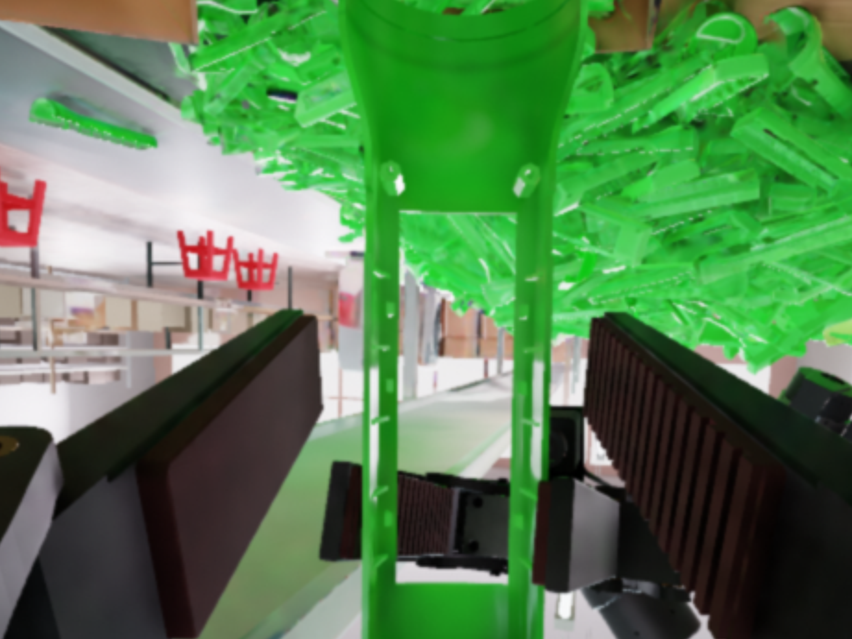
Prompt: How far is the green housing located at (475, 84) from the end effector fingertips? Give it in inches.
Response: 3.0

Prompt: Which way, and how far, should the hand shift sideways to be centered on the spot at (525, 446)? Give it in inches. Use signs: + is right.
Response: +0.7

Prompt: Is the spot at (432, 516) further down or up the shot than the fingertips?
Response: down

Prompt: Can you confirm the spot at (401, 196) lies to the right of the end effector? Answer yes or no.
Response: no

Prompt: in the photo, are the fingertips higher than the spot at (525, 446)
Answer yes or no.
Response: yes

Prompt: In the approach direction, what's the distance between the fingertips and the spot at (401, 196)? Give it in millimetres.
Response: 27

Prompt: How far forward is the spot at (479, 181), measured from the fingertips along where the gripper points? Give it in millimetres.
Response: 29

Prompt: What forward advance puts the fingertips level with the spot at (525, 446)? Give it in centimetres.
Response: 1.0

